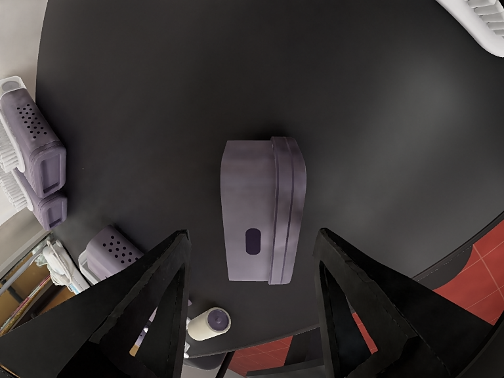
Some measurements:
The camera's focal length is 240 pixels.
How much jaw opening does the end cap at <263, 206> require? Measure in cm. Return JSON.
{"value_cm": 3.2}
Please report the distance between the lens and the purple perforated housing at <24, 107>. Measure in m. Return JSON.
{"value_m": 0.171}
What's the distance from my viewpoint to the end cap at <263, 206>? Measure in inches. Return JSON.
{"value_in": 3.6}
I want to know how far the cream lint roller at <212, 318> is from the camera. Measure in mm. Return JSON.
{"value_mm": 222}
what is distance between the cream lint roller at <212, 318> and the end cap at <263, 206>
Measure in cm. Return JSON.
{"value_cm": 18.7}
